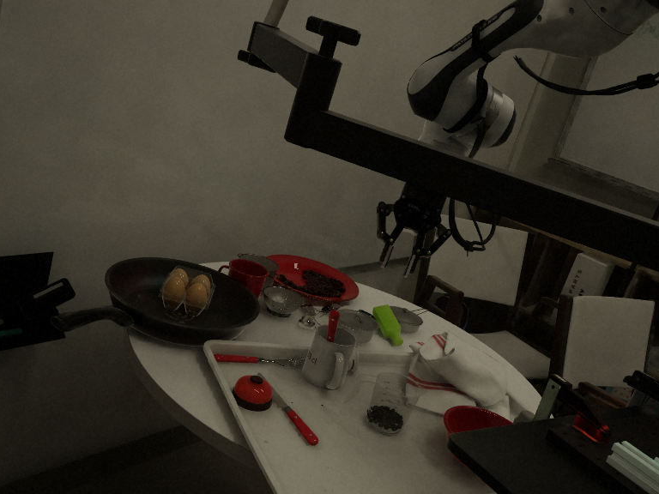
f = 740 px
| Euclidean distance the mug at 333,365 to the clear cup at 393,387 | 0.11 metres |
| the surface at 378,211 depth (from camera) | 1.24 metres |
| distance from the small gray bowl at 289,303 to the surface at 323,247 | 0.76 metres |
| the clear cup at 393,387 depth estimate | 1.34 metres |
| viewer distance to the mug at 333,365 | 1.36 metres |
